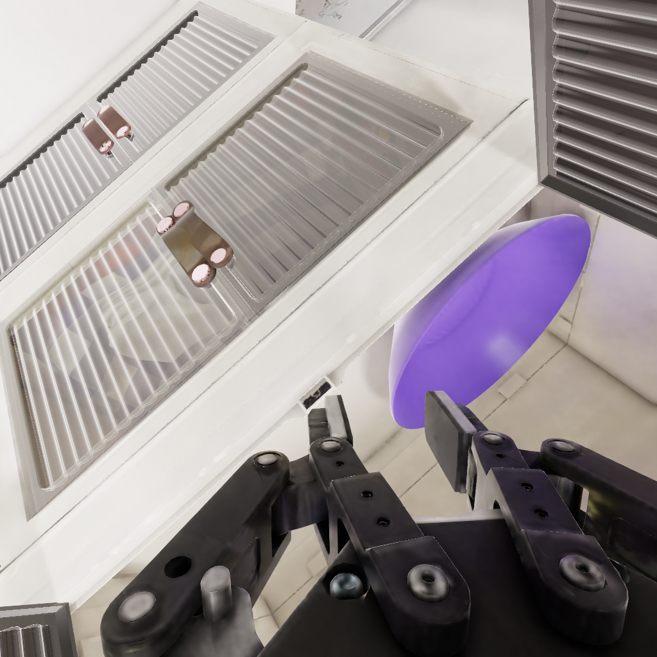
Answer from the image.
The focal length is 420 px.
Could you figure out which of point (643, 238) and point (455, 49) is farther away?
point (455, 49)
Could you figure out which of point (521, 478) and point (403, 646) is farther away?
point (521, 478)
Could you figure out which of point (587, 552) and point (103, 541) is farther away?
point (103, 541)
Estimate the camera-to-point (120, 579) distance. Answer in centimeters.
around 33.3 centimetres
